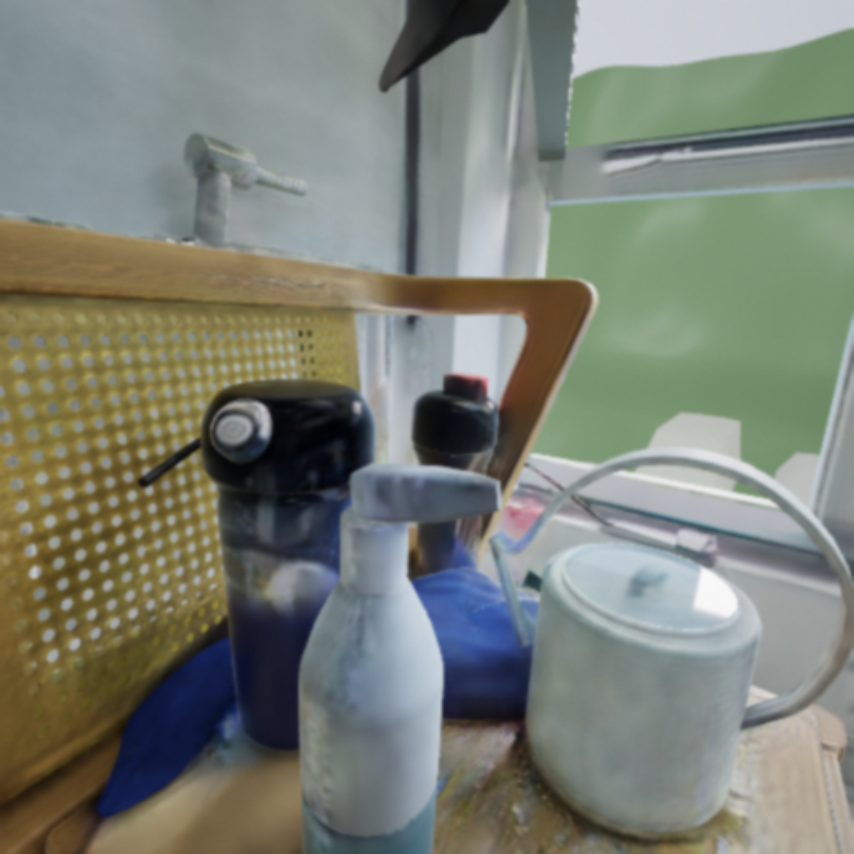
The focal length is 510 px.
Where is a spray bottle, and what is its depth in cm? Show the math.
Pixel: (372, 789)
Edges: (298, 715), (442, 715)
Size in the image = 442 - 298 = 144 px
Physical size ≈ 6.3 cm
Distance = focal length · physical size / size in the image = 510 · 6.3 / 144 = 22.3 cm
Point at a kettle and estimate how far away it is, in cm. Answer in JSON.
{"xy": [649, 726], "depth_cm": 27.3}
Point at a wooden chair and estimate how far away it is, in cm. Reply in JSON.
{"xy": [69, 779], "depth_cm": 30.6}
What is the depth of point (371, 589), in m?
0.213
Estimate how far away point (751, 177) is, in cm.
78.2
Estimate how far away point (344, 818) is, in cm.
21.9
